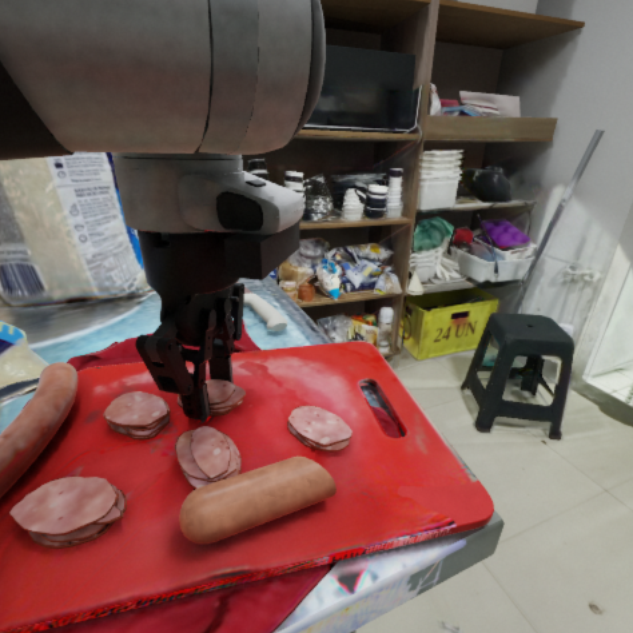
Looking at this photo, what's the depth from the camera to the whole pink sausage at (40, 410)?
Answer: 294 millimeters
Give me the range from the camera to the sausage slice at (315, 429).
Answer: 308 millimeters
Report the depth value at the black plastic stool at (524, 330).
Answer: 1489 millimeters
